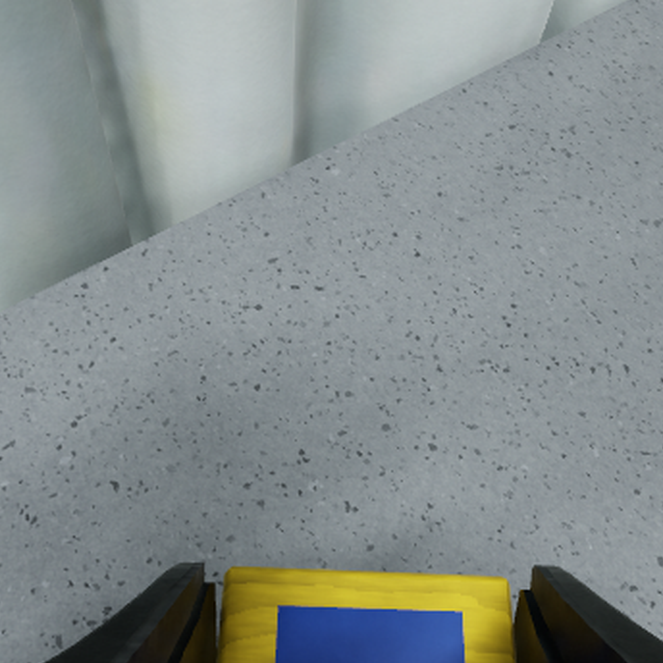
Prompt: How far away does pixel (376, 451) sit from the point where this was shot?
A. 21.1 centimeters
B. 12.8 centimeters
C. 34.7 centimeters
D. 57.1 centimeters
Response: A. 21.1 centimeters

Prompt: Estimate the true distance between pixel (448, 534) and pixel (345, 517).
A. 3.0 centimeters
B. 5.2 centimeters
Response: A. 3.0 centimeters

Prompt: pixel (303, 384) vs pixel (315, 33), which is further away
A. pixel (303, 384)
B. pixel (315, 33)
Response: B. pixel (315, 33)

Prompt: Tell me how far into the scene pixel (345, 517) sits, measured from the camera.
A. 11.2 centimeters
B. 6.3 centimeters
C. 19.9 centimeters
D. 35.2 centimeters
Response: C. 19.9 centimeters

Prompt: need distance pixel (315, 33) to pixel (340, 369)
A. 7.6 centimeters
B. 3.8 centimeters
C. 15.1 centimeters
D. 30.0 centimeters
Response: C. 15.1 centimeters

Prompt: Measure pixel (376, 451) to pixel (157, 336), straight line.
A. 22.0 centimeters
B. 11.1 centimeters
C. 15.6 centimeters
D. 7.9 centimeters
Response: D. 7.9 centimeters

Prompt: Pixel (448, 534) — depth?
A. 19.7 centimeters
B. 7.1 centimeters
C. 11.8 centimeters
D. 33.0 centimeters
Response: A. 19.7 centimeters

